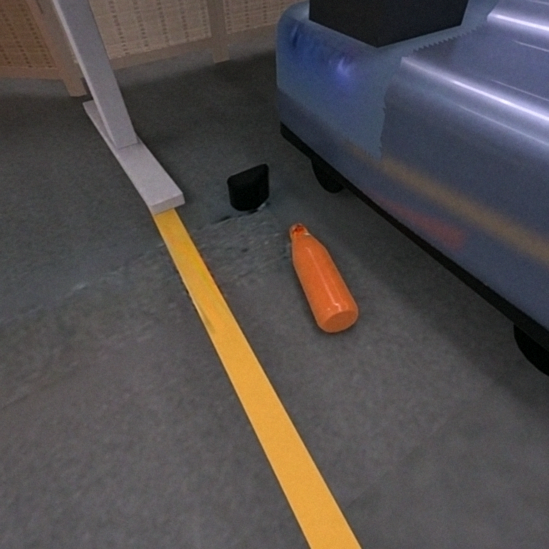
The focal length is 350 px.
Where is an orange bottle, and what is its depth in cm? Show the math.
Location: (320, 269)
Edges: (301, 285), (336, 268)
Size in the image = √((336 − 301)² + (285 − 268)²) = 39 px
Actual size ≈ 5.9 cm
Distance = focal length × actual size / size in the image = 350 × 5.9 / 39 = 52.9 cm
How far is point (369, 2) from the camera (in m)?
0.388
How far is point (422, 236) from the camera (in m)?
0.470
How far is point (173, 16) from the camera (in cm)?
108.4
